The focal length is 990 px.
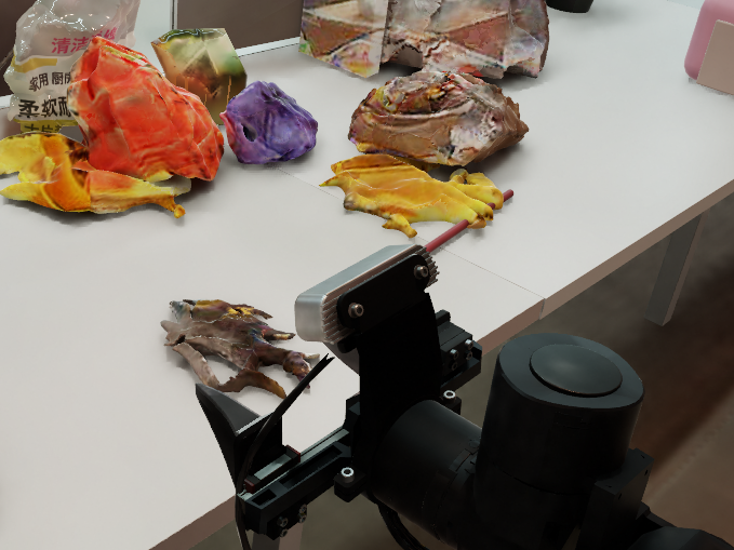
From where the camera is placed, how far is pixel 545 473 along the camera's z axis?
1.352 ft

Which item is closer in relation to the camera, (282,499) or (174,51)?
(282,499)

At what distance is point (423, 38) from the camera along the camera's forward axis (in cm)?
149.4

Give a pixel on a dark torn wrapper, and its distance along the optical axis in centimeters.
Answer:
(234,326), 84.0 centimeters

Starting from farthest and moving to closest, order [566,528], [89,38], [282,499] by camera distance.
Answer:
[89,38] → [282,499] → [566,528]

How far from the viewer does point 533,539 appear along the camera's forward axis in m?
0.42

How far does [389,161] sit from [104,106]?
348mm

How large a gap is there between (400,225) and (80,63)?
0.39 metres

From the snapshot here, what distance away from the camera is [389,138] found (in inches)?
47.53

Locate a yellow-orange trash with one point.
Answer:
[45,179]

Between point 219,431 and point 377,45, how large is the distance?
1065 millimetres

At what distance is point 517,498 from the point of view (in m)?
0.42

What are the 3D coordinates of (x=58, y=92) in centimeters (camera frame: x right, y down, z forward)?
(-34.8, -20.7, 110.4)

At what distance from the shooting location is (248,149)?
1153 millimetres

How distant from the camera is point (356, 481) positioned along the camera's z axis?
18.75 inches

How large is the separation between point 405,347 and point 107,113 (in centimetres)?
66.0

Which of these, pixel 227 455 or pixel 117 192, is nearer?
pixel 227 455

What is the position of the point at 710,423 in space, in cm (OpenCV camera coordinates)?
(72.7, 31.5, 215.6)

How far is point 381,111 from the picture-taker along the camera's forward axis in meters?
1.28
